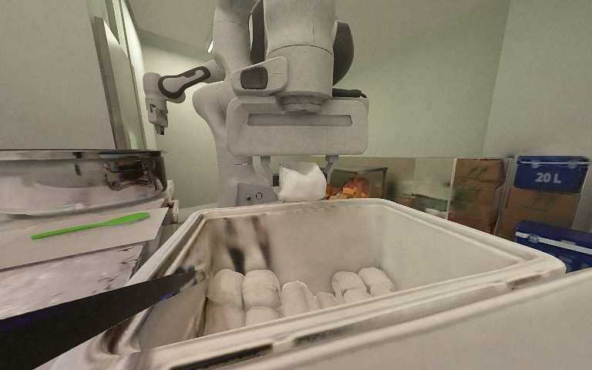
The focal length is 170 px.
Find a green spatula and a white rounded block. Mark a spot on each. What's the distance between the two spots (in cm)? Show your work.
Green spatula: pixel (116, 220), depth ≈ 49.2 cm
White rounded block: pixel (304, 186), depth ≈ 22.8 cm
Offset in the image plane ≈ 52.9 cm
Depth offset = 49.2 - 22.8 = 26.4 cm
Straight-line distance = sqrt(offset in the image plane^2 + depth offset^2) = sqrt(52.9^2 + 26.4^2) = 59.1 cm
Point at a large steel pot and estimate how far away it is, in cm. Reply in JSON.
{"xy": [71, 185], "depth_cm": 53.7}
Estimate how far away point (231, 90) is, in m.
0.470
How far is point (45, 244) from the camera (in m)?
0.366
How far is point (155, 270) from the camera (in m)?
0.189
